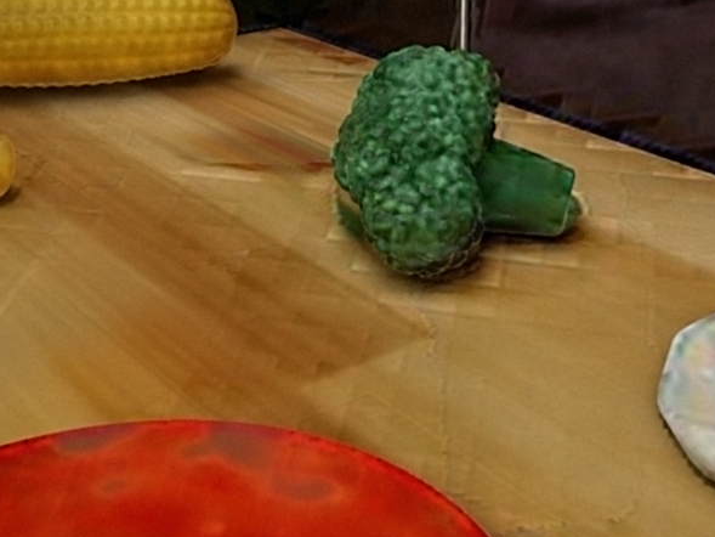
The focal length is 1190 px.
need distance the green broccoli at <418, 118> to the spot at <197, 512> About 3.9 in apart.
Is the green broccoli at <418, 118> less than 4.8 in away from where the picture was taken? no
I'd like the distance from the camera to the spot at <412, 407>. Roughly 7.7 in from the viewpoint.
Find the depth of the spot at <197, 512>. Close to 6.4 in.
